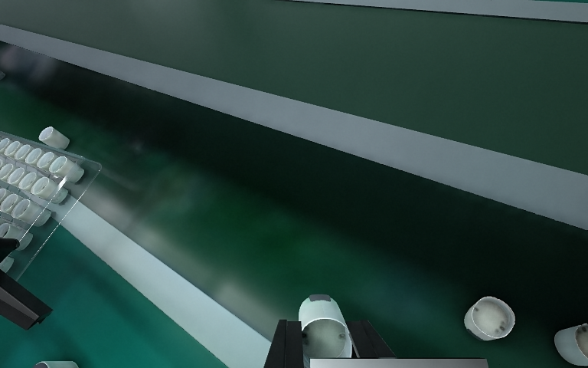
1. quick q: the white casing at (485, 319) under 50 centimeters from the cam? Write 1 for yes and 0 for no.
1
2. What distance separates the surface at (73, 45) from the camera, in centimeters? Roughly is fine.
78 centimeters
3. Estimate how far from the lens the surface at (469, 165) is. In centimeters, please. Roughly is fine.
34 centimeters
4. I want to know how far the surface at (101, 303) is from the camera. In centimeters, please. Roughly is fine.
38 centimeters
5. what depth is the surface at (145, 327) at
In centimeters, please. Roughly is fine.
35 centimeters
6. What's the z-distance of the surface at (416, 333) from the camera, in centimeters? Roughly is fine.
28 centimeters
